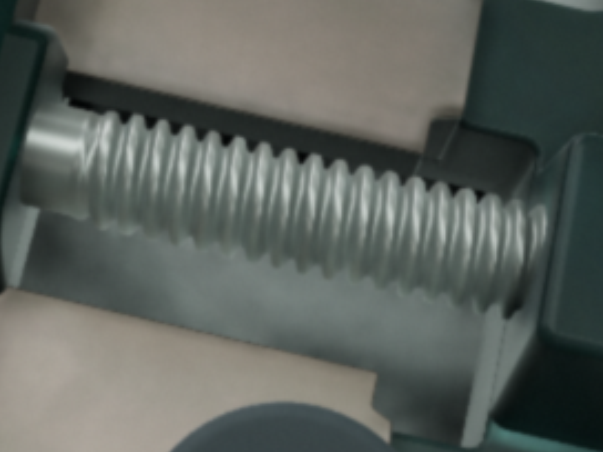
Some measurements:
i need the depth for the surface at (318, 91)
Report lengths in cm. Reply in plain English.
23.0 centimetres from the camera.
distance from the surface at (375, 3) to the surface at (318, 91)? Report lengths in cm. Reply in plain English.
About 1.4 centimetres, straight-line.
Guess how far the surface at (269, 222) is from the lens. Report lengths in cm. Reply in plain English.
Roughly 21.3 centimetres from the viewpoint.
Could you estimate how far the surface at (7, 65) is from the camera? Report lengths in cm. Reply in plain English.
Maybe 21.1 centimetres.
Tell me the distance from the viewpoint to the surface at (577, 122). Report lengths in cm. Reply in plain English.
Depth: 23.6 centimetres.
